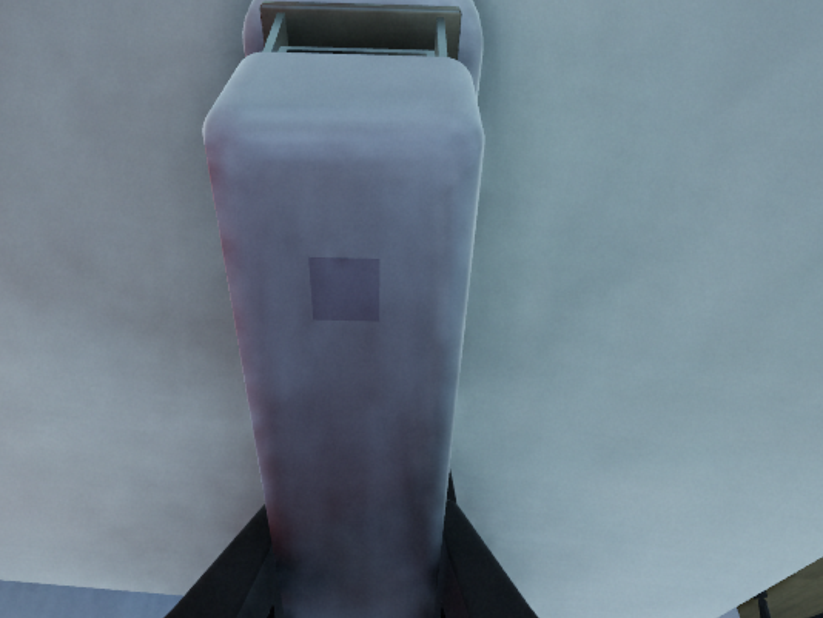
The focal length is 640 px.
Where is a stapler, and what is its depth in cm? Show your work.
Location: (355, 312)
Opposite edges: (236, 331), (463, 337)
Span in pixels = √((463 - 236)² + (337 - 331)²) = 227 px
Physical span ≈ 2.1 cm
Depth = focal length · physical span / span in pixels = 640 · 2.1 / 227 = 5.9 cm
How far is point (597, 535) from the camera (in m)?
0.174
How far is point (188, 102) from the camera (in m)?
0.084
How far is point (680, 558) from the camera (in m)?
0.184
